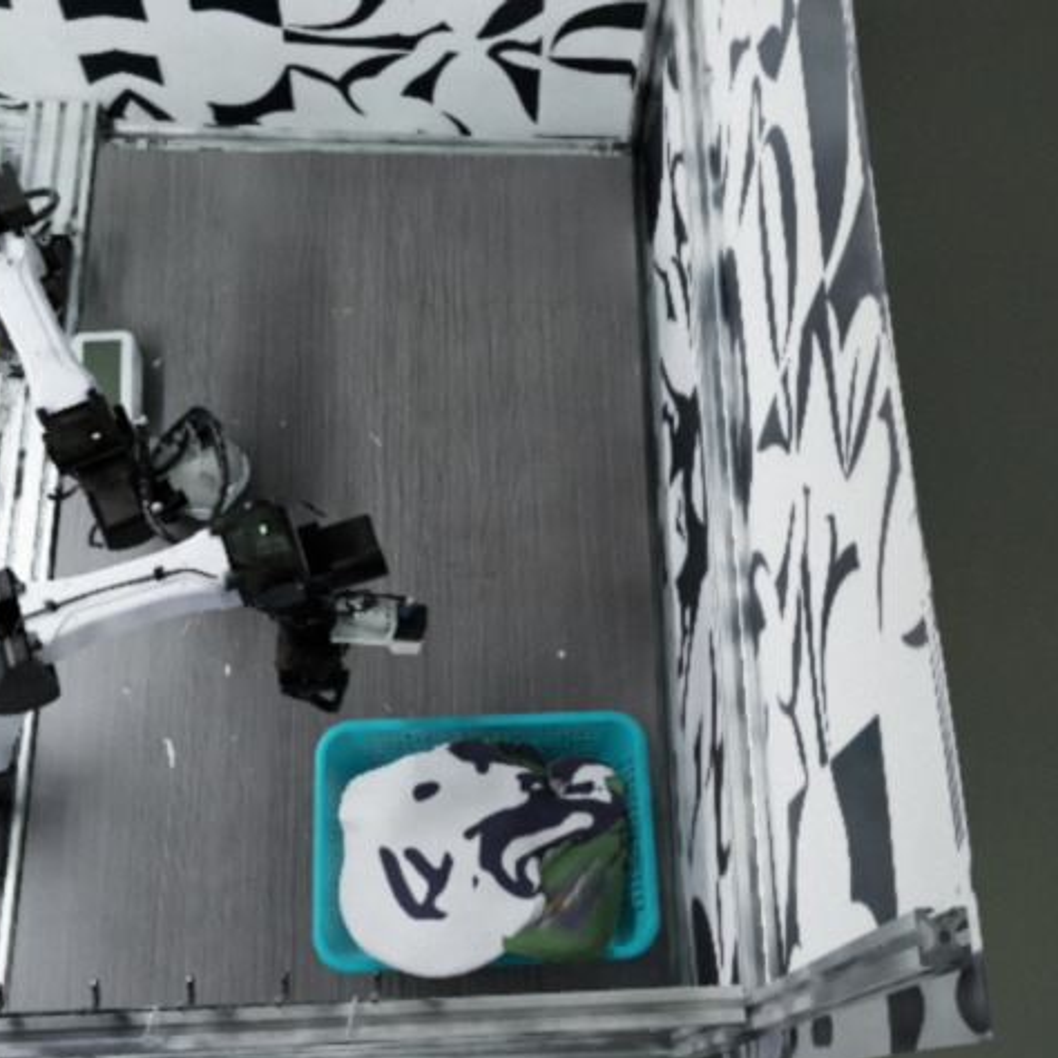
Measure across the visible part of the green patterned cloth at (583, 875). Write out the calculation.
True span: about 9.2 cm
Endpoints: (546, 856), (620, 895)
Span in the image = sqrt((620 - 546)^2 + (895 - 856)^2) = 84 px
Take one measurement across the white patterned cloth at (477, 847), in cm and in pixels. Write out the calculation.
True span: about 24.6 cm
Endpoints: (477, 739), (477, 968)
Span in the image = 968 - 739 = 229 px
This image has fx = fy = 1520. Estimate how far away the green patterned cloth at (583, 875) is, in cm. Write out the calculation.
Distance from the camera = focal length * true span / span in the image = 1520 * 9.2 / 84 = 166.5 cm
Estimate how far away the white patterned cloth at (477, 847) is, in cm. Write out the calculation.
Distance from the camera = focal length * true span / span in the image = 1520 * 24.6 / 229 = 163.3 cm
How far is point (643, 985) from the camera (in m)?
1.671
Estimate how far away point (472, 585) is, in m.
1.825
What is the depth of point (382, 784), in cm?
162.1
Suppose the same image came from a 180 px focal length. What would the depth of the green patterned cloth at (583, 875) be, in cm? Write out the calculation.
Distance from the camera = focal length * true span / span in the image = 180 * 9.2 / 84 = 19.7 cm
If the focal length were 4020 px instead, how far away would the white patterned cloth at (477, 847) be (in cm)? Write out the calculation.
Distance from the camera = focal length * true span / span in the image = 4020 * 24.6 / 229 = 431.8 cm
